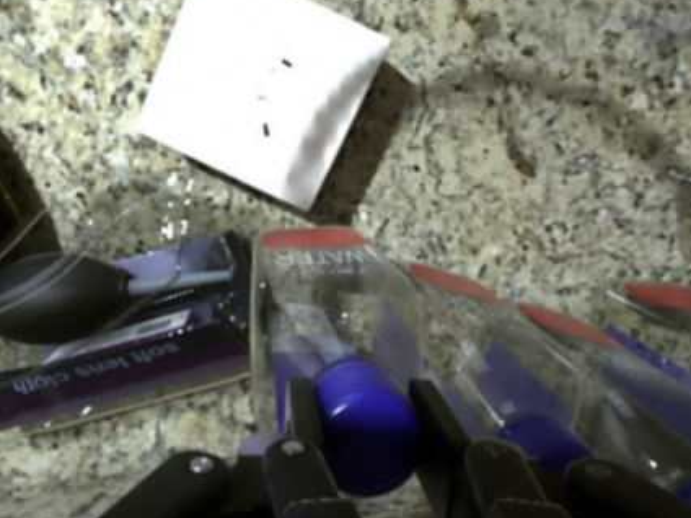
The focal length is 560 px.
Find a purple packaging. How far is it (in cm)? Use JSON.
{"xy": [59, 326], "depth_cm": 27.3}
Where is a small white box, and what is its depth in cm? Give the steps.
Pixel: (258, 65)
Opposite edges: (168, 39), (350, 126)
Span in the image = √((350 − 168)² + (126 − 39)²) = 202 px
True span ≈ 10.4 cm
Distance = focal length × true span / span in the image = 560 × 10.4 / 202 = 28.8 cm
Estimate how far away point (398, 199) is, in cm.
34.8
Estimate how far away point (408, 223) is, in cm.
35.0
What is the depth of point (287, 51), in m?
0.290
